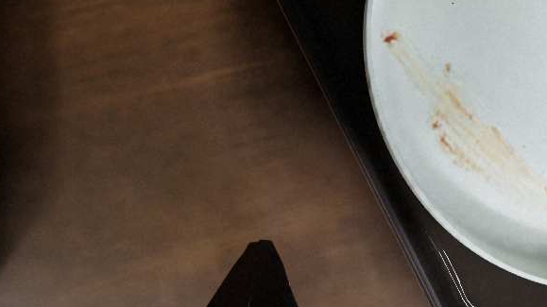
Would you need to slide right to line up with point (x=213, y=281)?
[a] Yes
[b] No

b

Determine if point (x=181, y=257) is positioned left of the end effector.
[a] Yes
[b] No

a

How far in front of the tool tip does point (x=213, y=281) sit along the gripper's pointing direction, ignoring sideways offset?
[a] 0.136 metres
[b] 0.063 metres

b

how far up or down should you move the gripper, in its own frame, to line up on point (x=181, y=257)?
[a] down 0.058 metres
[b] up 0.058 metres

a

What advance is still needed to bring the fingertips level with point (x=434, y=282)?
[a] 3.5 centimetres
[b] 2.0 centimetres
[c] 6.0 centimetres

c

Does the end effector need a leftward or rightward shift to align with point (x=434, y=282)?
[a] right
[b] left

a

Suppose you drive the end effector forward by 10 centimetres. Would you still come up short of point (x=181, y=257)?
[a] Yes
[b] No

b

